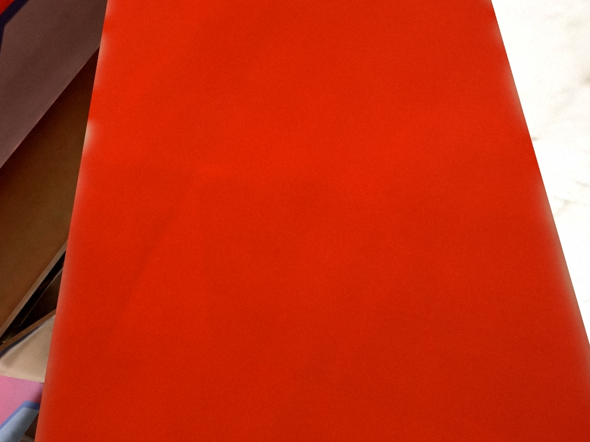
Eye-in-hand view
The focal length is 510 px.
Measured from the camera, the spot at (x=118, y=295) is 5.9cm away.
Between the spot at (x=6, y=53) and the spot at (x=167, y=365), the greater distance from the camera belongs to the spot at (x=6, y=53).
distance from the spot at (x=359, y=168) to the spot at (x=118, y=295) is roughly 3.3cm
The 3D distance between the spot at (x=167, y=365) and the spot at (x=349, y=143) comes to 3.5cm.
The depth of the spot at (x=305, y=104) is 7.0cm.
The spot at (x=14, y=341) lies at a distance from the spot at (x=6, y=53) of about 10.3cm.
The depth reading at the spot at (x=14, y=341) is 18.5cm.
